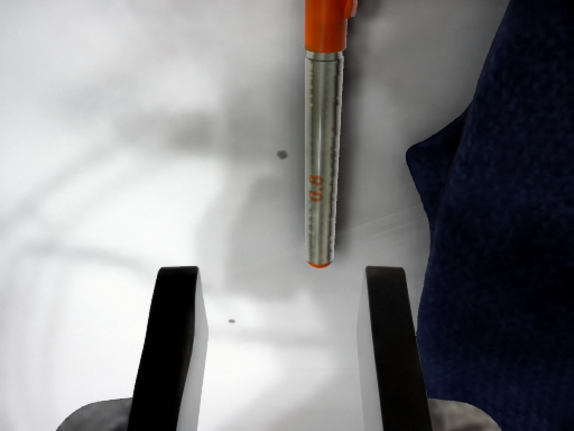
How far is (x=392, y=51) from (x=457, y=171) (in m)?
0.043

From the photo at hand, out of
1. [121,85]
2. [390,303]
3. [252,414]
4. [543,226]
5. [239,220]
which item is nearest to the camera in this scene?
[390,303]

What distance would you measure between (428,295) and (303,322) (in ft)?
0.178

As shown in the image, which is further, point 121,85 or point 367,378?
point 121,85

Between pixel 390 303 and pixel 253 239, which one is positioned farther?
pixel 253 239

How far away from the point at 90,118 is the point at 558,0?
144mm

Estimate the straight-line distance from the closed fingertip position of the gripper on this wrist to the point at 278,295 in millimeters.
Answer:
119

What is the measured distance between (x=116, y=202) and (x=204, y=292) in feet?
0.154

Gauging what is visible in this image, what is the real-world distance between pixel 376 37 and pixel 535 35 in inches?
2.01

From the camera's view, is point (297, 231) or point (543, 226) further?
point (297, 231)

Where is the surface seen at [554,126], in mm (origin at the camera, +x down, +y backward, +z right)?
(-23, -169, 70)

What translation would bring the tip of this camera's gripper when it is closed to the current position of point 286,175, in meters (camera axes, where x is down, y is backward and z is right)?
(-0.029, -0.097, 0.001)

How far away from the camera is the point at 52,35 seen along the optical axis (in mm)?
200

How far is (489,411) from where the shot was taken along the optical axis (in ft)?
0.752

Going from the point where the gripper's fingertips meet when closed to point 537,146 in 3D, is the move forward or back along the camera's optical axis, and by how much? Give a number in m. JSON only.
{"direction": "forward", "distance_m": 0.051}

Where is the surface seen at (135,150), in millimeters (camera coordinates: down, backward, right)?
(-22, -216, -51)

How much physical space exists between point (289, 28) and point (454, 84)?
0.056m

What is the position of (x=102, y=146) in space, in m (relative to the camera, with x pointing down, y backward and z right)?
(-0.023, -0.216, -0.062)

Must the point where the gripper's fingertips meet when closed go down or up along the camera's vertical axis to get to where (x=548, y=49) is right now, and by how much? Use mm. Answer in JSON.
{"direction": "up", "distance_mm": 57}

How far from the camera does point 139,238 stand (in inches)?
9.09

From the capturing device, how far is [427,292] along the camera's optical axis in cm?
21.4

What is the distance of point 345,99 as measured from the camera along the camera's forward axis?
208 mm

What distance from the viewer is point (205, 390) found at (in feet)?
0.857

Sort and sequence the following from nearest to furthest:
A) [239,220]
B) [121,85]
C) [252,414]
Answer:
[121,85] < [239,220] < [252,414]

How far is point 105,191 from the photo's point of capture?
22.3 cm

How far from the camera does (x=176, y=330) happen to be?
4.10 inches

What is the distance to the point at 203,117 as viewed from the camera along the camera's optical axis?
0.211m
